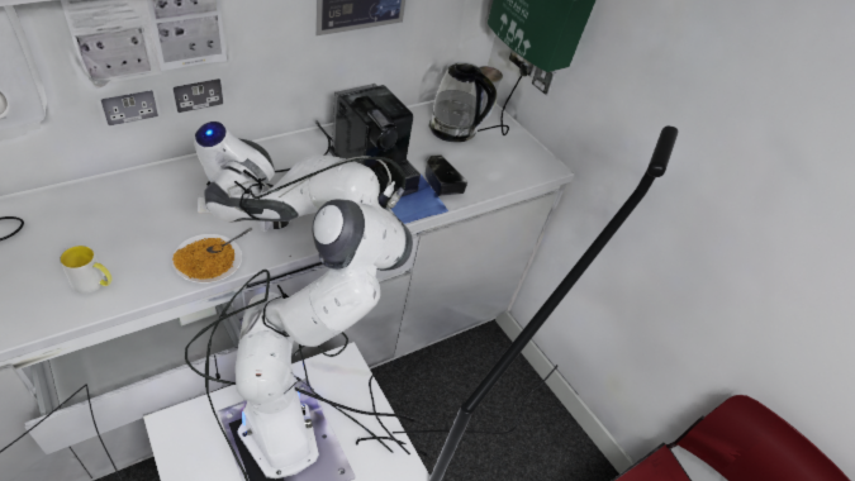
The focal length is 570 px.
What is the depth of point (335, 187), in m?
1.05
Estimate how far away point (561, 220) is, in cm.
215.1
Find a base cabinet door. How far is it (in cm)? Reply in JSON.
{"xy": [462, 267], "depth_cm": 212.9}
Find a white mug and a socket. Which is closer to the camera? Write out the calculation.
White mug: pixel (88, 276), depth: about 146.5 cm
Socket: pixel (137, 112), depth: about 170.2 cm
Depths: 146.5 < 170.2
Answer: white mug
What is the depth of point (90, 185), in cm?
176.4
